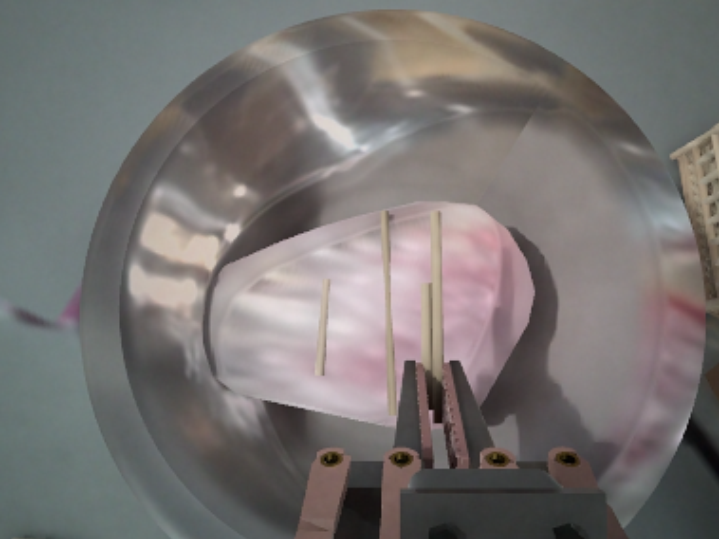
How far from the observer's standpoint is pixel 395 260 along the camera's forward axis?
26.0 cm

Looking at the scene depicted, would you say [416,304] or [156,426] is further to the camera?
[416,304]

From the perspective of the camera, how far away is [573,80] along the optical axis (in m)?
0.236

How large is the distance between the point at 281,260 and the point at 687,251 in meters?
0.193

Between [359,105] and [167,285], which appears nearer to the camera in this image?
[167,285]

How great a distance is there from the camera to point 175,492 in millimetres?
211

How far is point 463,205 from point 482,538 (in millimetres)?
218

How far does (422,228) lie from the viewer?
10.41 inches

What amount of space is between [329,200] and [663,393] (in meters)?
0.215

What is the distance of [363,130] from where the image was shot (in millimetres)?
294

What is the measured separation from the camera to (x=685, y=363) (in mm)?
206

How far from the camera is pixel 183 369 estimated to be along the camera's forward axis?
0.249m

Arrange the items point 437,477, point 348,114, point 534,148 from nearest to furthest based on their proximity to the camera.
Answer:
1. point 437,477
2. point 534,148
3. point 348,114

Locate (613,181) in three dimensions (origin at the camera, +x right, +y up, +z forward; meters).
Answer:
(0.120, 0.042, 0.232)

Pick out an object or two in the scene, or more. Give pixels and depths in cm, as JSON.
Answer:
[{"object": "loose stick", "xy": [435, 243], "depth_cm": 20.1}]

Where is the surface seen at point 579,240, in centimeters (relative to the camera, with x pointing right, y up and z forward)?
(11.6, 1.6, 26.1)

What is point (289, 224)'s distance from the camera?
0.324 meters

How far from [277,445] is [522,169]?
198mm
